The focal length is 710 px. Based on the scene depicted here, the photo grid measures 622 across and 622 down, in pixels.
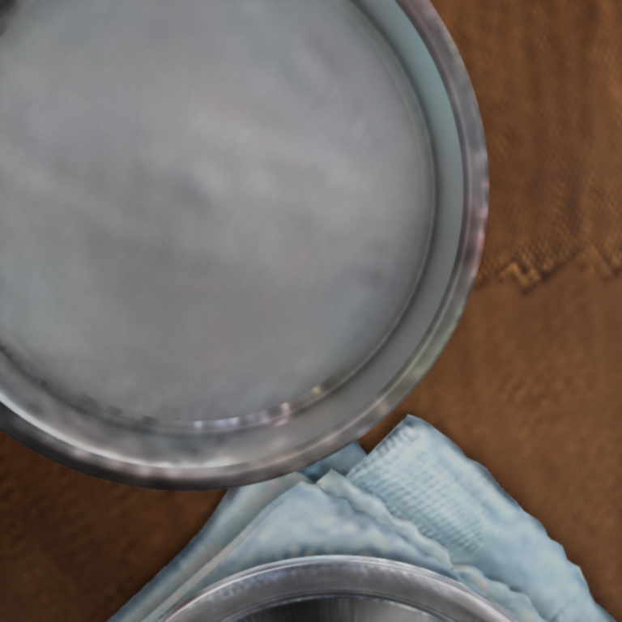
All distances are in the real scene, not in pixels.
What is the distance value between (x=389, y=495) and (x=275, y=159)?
8.0 cm

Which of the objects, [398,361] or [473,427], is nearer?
[398,361]

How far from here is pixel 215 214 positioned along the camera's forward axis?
83 mm

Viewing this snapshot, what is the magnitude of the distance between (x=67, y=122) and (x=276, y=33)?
26 mm

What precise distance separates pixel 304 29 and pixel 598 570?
12.2cm

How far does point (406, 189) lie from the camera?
0.08m

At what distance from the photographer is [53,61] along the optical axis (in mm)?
80

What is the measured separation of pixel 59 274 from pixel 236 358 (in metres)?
0.02

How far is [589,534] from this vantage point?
0.469 ft

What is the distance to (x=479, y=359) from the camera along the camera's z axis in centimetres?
13.7

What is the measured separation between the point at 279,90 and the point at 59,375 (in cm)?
4.3

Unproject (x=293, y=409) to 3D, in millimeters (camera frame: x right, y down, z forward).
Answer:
(-2, 12, 87)

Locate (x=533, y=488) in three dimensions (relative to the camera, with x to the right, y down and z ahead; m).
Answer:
(0.044, 0.035, 0.141)

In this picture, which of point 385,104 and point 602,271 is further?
point 602,271

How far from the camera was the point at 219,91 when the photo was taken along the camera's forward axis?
0.08 meters

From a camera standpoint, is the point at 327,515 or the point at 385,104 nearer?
the point at 385,104

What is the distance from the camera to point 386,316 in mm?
85

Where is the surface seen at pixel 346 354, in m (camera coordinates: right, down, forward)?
(0.004, 0.005, 0.086)

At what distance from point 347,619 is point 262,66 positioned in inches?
4.13

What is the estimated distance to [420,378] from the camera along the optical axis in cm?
7.9

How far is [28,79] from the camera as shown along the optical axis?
0.263 ft
